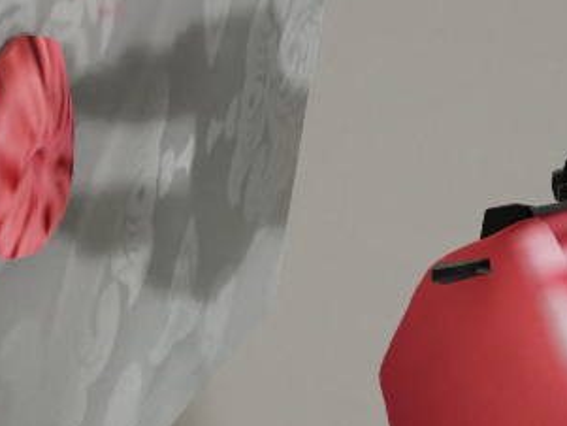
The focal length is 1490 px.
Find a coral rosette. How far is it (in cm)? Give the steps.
Position in the image: (31, 168)
Endpoints: (13, 257), (26, 36)
Apparent size = √((26 - 13)² + (257 - 36)²) = 221 px
Physical size ≈ 5.0 cm
Depth = focal length · physical size / apparent size = 1490 · 5.0 / 221 = 33.7 cm
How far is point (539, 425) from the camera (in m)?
0.174
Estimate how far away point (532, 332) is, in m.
0.174
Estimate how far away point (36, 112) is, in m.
0.329
